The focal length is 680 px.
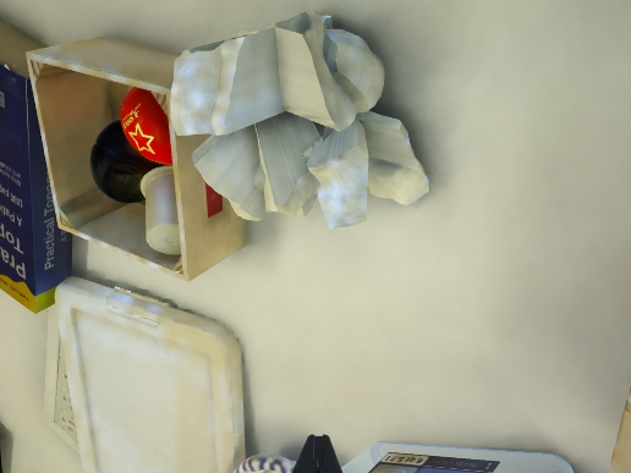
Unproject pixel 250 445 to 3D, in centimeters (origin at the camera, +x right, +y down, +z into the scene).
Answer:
(-5.8, 18.4, 59.8)

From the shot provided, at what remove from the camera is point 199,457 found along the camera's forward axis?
0.61 m

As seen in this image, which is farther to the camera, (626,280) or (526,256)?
(526,256)

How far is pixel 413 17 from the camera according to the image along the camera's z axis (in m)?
0.36

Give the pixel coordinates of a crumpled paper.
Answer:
[316, 117]

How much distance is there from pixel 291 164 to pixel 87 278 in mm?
350

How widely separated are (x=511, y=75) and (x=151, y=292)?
37.1 centimetres

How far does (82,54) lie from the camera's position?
0.45 meters

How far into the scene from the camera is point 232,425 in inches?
22.44

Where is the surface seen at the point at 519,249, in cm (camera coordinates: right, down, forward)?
(11.3, 0.7, 37.6)

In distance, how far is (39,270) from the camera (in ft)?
2.00

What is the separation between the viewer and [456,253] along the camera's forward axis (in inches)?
15.75

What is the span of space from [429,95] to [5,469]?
2.853 ft

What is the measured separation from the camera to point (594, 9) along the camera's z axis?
1.010 ft

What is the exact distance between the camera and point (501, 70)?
13.50 inches

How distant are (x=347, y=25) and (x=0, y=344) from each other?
0.62m

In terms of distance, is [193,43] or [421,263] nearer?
[421,263]

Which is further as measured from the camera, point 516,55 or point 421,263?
point 421,263
